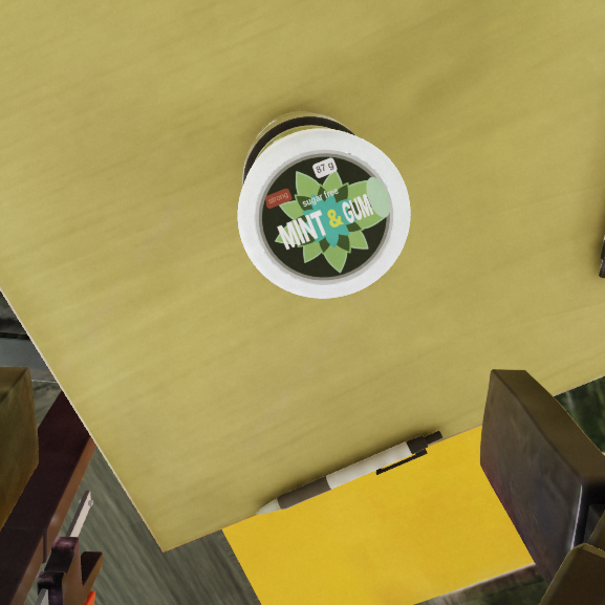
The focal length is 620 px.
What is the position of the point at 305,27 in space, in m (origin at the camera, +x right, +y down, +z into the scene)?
(0.000, -0.158, 0.344)

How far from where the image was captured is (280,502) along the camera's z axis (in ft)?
1.441

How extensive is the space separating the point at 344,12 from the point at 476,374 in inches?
9.66

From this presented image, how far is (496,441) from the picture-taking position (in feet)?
0.384

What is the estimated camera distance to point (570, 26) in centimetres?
35.5

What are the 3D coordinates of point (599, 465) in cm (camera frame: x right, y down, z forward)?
(4.1, 2.2, 9.0)

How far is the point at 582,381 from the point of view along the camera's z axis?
1.417 ft

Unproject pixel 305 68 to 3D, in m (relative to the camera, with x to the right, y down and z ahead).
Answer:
(0.000, -0.137, 0.352)

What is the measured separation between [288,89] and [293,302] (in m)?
0.132

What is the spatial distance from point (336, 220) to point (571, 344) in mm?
268

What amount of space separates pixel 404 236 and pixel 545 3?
0.718 ft

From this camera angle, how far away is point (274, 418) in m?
0.427

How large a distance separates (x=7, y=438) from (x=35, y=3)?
31.3 centimetres

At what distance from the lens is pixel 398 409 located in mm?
430

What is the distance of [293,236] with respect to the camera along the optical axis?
0.718ft

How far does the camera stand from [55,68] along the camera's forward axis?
0.341m

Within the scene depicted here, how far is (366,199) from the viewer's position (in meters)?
0.216
